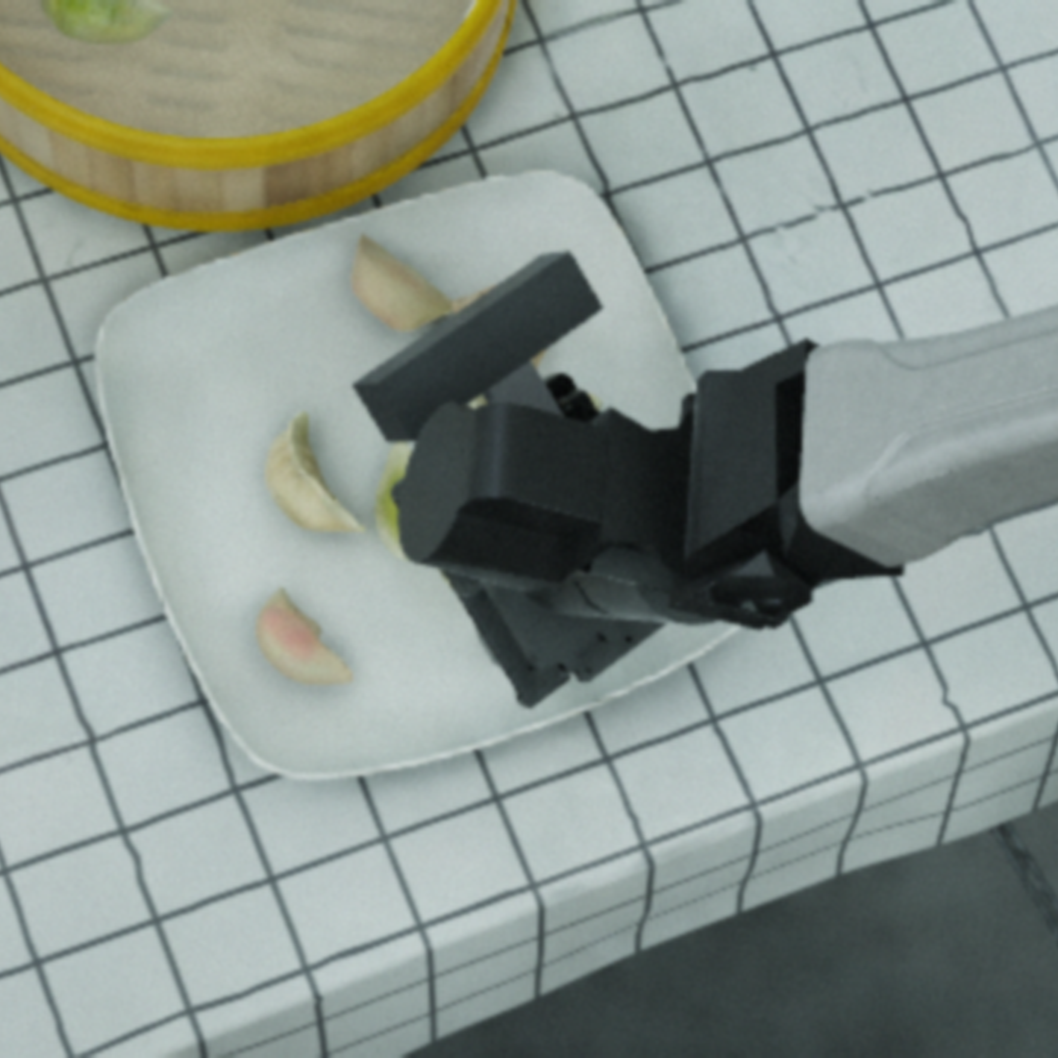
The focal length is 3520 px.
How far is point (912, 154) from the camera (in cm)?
154.1
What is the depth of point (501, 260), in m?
1.49
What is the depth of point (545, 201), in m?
1.49
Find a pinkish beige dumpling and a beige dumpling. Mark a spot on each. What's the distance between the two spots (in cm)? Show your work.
Pinkish beige dumpling: at (277, 639), depth ≈ 138.8 cm
Beige dumpling: at (395, 304), depth ≈ 145.2 cm
Gap across the image ≈ 14.1 cm
Depth gap = 145.2 − 138.8 = 6.4 cm
Straight-line distance = √(gap across the image² + depth gap²) = √(14.1² + 6.4²) = 15.5 cm
